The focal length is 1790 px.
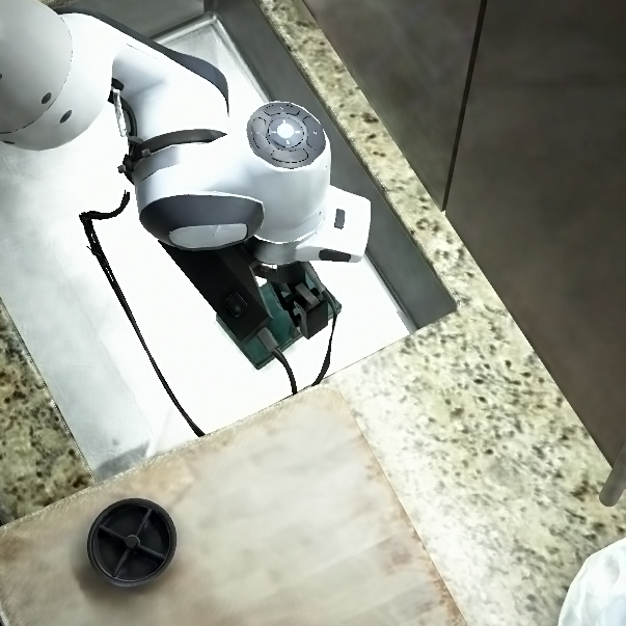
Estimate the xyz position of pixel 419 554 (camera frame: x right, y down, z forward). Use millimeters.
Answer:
(97, 220, 1624)

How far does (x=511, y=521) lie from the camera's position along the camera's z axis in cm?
167.7

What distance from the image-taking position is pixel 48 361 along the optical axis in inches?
74.94

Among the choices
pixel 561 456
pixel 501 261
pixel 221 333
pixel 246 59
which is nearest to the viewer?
pixel 501 261

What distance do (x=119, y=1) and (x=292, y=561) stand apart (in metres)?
0.71

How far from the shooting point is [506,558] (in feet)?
5.45

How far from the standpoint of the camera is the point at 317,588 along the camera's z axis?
5.275ft

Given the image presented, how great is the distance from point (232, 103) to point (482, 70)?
1098mm

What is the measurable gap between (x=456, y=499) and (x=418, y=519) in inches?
1.61

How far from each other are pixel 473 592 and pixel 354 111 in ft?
1.73

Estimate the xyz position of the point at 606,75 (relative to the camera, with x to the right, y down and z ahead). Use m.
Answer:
(0.139, -0.112, 0.844)

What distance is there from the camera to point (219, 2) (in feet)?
6.80

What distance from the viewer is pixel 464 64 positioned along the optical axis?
995 millimetres

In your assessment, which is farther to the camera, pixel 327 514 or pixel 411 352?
pixel 411 352

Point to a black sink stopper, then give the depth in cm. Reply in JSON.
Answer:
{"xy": [141, 543], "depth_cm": 161.3}

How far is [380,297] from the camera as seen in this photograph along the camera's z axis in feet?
6.38

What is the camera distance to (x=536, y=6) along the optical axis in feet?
2.89
